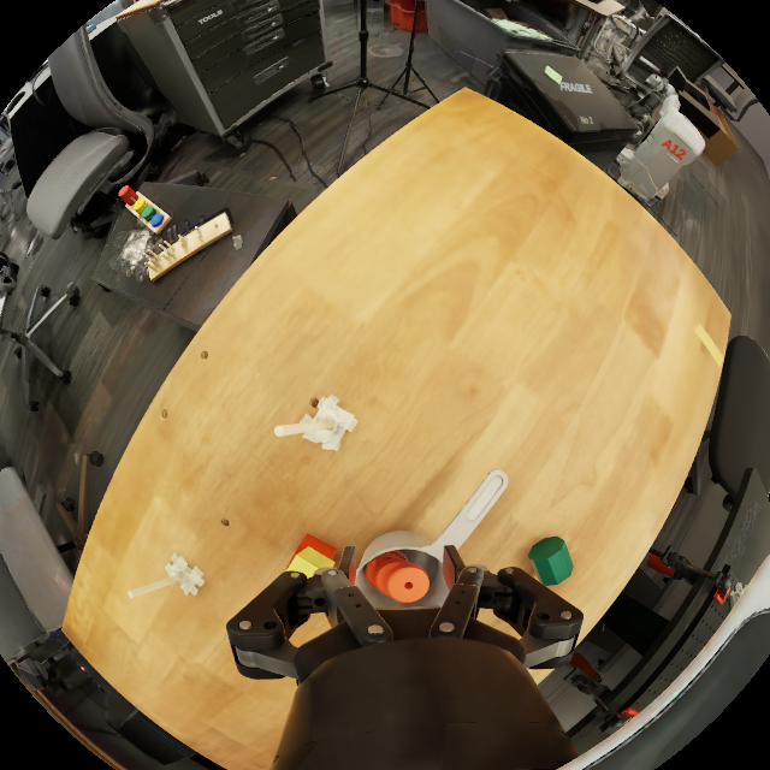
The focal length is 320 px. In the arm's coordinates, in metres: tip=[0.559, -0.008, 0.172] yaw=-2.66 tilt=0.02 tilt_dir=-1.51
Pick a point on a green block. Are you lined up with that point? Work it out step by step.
Green block: at (543, 557)
Spot straight below the gripper: (394, 515)
Offset right in the picture ~ 0.143 m
Offset up in the picture ~ -0.046 m
Picture right, in the arm's axes = (cos(yaw), sin(yaw)) = (cos(-2.66), sin(-2.66)) = (-0.886, -0.463)
Picture up, in the arm's axes = (-sin(yaw), cos(yaw)) = (0.463, -0.886)
Move = offset right * picture right + offset up * picture up = 0.143 * (-0.886, -0.463) + (-0.046) * (0.463, -0.886) = (-0.148, -0.025) m
Target = tip + move = (0.559, -0.008) + (-0.148, -0.025) = (0.411, -0.033) m
Distance to move = sqrt((-0.148)**2 + (-0.025)**2) = 0.150 m
Lined up (within 0.02 m)? 0.150 >= 0.02, so no
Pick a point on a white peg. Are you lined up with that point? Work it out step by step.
White peg: at (331, 424)
Spot straight below the gripper: (394, 515)
Offset right in the picture ~ -0.056 m
Offset up in the picture ~ 0.087 m
Picture right, in the arm's axes = (cos(yaw), sin(yaw)) = (cos(-2.66), sin(-2.66)) = (-0.886, -0.463)
Picture up, in the arm's axes = (-sin(yaw), cos(yaw)) = (0.463, -0.886)
Move = offset right * picture right + offset up * picture up = -0.056 * (-0.886, -0.463) + 0.087 * (0.463, -0.886) = (0.090, -0.051) m
Target = tip + move = (0.559, -0.008) + (0.090, -0.051) = (0.649, -0.059) m
Distance to move = sqrt(0.090**2 + (-0.051)**2) = 0.103 m
Lined up (within 0.02 m)? 0.103 >= 0.02, so no
